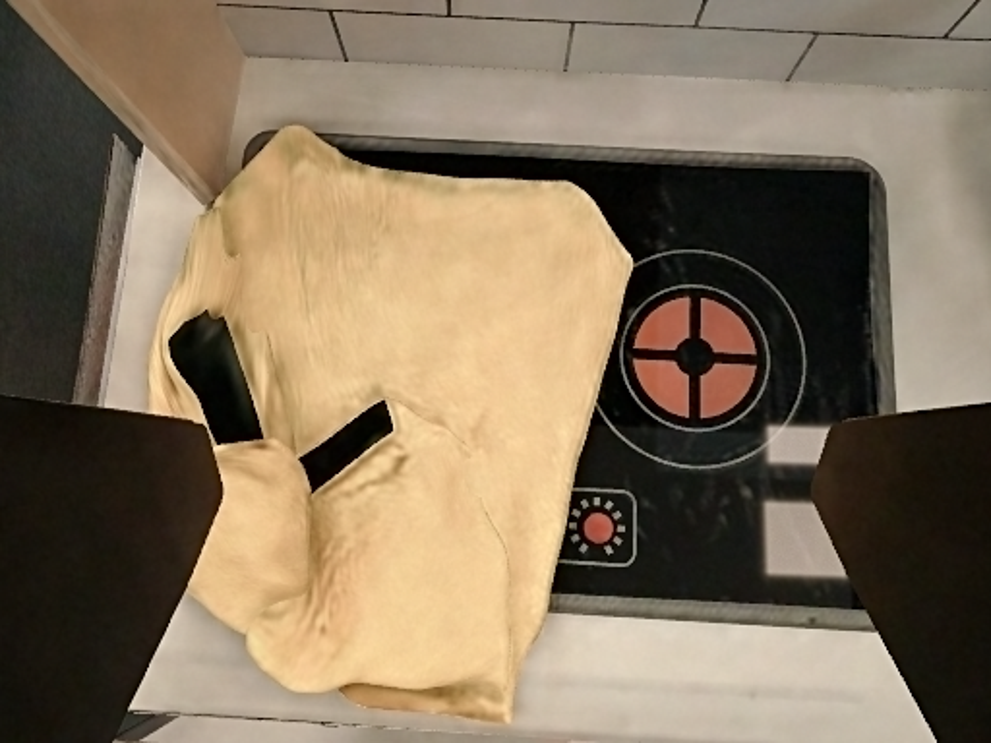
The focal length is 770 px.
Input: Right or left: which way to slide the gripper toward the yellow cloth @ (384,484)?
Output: left
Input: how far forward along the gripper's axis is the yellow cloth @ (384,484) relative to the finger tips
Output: 14.2 cm
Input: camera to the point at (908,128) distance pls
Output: 34.1 cm
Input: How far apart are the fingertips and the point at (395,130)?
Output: 27.8 cm
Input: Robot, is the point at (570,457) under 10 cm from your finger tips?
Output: no
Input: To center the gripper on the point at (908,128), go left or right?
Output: right
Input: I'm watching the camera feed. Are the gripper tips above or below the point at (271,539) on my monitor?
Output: above
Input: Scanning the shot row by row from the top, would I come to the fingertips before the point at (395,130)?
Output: no
